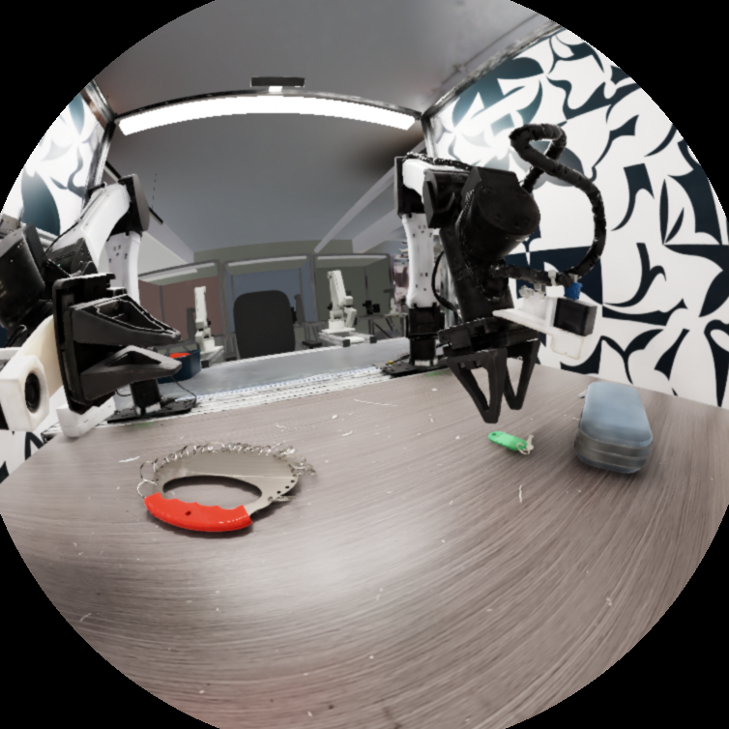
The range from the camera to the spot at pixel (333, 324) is 132 cm.
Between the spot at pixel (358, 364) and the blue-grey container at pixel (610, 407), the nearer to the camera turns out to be the blue-grey container at pixel (610, 407).
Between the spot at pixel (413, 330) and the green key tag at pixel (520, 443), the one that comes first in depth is the green key tag at pixel (520, 443).
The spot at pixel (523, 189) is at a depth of 16 cm.
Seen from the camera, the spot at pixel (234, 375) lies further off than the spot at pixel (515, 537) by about 56 cm.
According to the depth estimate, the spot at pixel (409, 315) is 55 cm from the camera.
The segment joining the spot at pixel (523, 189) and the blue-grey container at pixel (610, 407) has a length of 24 cm.
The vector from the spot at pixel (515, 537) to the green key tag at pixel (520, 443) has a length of 13 cm.
